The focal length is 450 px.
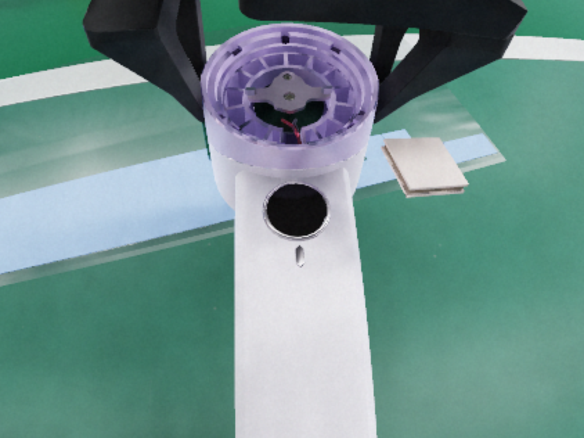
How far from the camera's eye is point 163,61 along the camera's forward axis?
0.368ft

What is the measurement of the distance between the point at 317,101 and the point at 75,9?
0.390 metres

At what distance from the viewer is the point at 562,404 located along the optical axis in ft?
0.669

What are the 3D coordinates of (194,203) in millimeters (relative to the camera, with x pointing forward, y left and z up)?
(268, 58, 9)

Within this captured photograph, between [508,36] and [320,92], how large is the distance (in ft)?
0.260

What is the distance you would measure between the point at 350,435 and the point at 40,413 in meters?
0.163

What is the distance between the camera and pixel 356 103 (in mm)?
162

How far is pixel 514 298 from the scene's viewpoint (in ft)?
0.790

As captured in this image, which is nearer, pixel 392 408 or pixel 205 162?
pixel 392 408

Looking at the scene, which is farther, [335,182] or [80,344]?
[80,344]

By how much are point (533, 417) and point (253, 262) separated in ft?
0.580

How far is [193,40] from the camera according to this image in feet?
0.499

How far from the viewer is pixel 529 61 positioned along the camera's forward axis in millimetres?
386

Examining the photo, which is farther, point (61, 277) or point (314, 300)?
point (61, 277)

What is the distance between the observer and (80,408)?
0.194 m

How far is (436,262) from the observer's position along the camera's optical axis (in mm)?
253

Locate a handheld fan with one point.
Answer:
(271,147)

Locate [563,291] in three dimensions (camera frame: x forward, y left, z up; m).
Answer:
(0.244, -0.168, -0.046)
